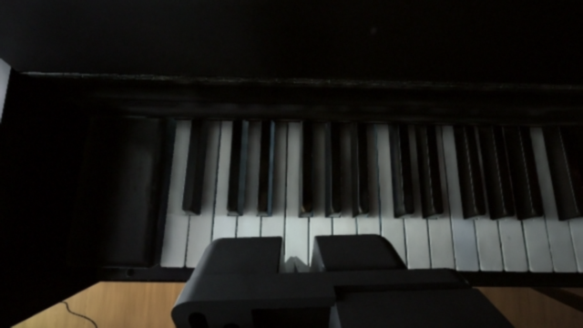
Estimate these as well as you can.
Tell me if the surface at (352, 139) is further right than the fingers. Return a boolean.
true
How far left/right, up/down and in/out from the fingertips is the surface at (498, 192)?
right by 20.1 centimeters, up by 3.6 centimeters and forward by 4.2 centimeters
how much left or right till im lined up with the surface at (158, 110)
left by 12.6 centimeters
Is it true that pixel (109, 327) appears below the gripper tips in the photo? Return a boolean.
true
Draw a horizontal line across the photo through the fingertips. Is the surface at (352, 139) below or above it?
above
